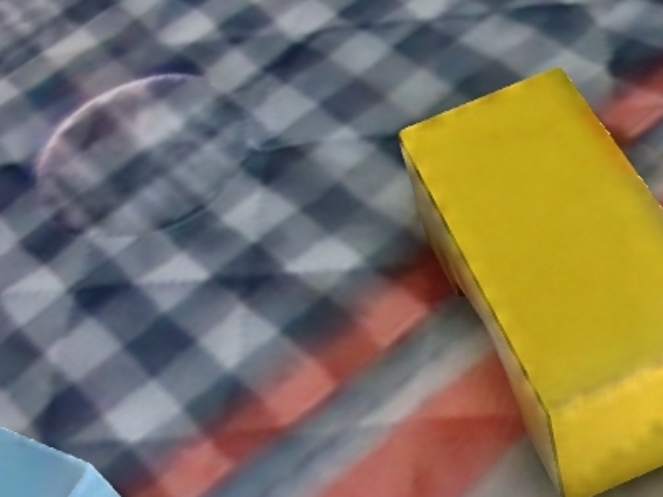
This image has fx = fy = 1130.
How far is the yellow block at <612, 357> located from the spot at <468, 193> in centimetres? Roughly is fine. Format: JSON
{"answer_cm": 4}
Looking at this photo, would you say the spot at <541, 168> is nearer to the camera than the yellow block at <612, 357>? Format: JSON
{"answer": false}
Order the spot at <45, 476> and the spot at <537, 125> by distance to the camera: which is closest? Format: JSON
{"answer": "spot at <45, 476>"}
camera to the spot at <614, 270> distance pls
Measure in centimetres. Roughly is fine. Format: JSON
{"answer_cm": 15}
